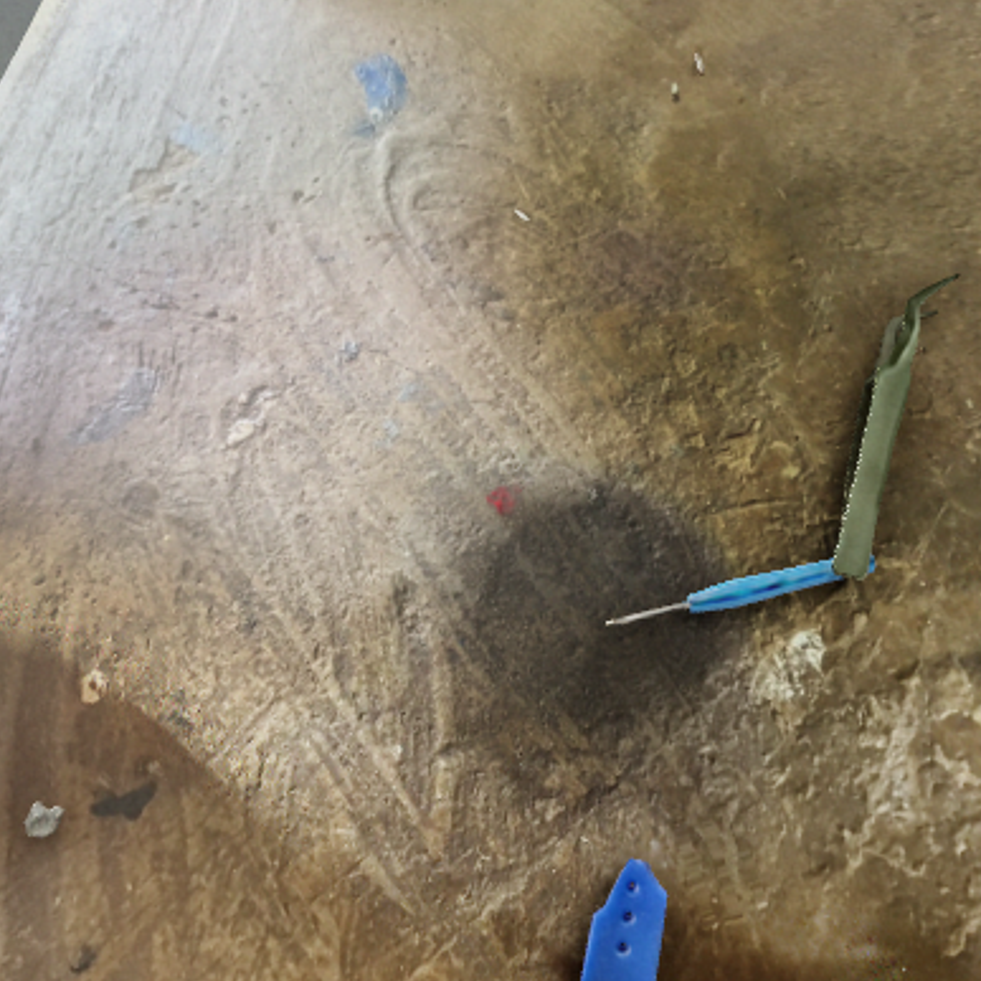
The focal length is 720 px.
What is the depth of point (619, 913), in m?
0.177
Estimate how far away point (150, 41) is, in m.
0.310
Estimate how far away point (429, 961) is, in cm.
18.0
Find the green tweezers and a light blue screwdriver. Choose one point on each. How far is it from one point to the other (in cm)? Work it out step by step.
Green tweezers: at (888, 373), depth ≈ 22.2 cm
Light blue screwdriver: at (814, 576), depth ≈ 20.6 cm
Difference in the image plane ≈ 6.8 cm
Depth difference = 22.2 − 20.6 = 1.6 cm
Distance = √(difference in the image plane² + depth difference²) = √(6.8² + 1.6²) = 7.0 cm
